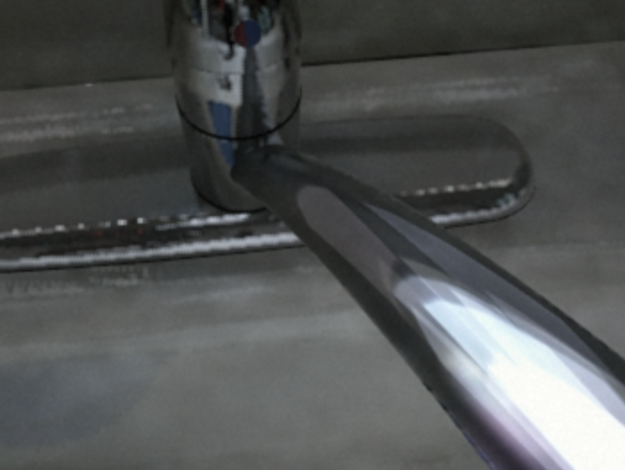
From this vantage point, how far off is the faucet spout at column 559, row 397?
around 83 millimeters
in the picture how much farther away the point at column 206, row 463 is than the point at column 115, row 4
around 54 millimeters
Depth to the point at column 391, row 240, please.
around 120 millimeters
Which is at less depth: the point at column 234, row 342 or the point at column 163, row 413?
the point at column 234, row 342
